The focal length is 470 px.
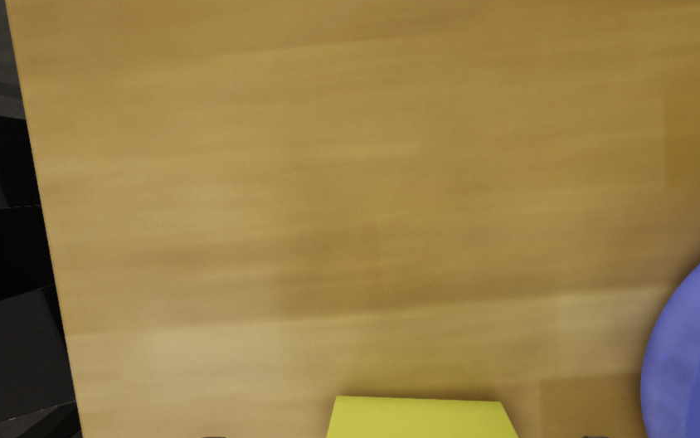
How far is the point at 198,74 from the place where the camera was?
0.142 meters

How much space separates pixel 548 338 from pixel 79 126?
0.157m

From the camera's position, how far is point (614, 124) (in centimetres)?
13.3

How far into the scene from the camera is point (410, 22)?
0.135 m

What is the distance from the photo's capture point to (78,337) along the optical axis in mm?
153

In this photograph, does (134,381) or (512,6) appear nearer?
(512,6)

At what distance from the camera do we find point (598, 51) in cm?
13.1

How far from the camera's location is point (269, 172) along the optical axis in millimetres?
143

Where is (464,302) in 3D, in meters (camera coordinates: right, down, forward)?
(0.035, 0.026, 0.141)

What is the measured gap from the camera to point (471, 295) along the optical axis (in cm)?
14.1

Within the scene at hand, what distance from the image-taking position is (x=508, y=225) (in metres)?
0.138

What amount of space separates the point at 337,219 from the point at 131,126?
68 mm

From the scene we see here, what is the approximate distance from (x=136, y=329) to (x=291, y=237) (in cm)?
5.8

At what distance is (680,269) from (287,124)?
0.126m

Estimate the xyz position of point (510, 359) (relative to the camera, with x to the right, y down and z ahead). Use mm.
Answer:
(50, 44, 142)
